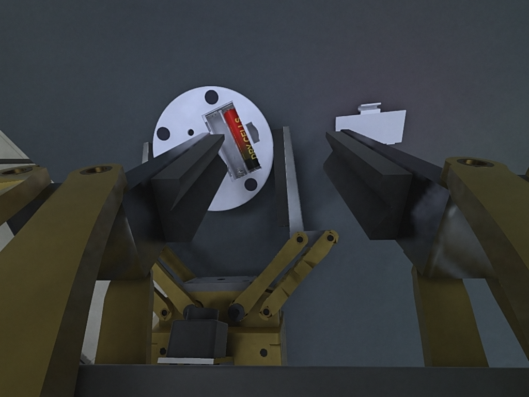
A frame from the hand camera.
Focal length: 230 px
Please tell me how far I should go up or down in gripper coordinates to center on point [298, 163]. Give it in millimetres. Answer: 25 mm down
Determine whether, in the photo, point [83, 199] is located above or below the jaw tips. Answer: Below
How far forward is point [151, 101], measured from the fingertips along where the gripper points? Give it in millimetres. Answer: Around 86 mm
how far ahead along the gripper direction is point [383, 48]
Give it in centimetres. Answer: Around 8 cm
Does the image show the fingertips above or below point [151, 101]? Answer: Below
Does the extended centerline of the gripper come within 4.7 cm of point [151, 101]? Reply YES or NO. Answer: NO
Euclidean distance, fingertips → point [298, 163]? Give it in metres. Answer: Around 0.07 m
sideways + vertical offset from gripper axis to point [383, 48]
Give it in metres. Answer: 0.08 m right, 0.06 m up
